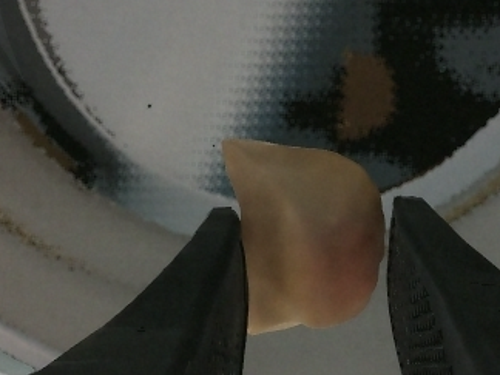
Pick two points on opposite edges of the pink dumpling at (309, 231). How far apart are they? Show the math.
True span: about 3.4 cm
Endpoints: (298, 146), (323, 328)
Span in the image = sqrt((323 - 298)^2 + (328 - 146)^2) = 184 px
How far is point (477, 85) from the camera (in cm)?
20.9
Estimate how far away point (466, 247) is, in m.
0.091
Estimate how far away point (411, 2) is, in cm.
20.4
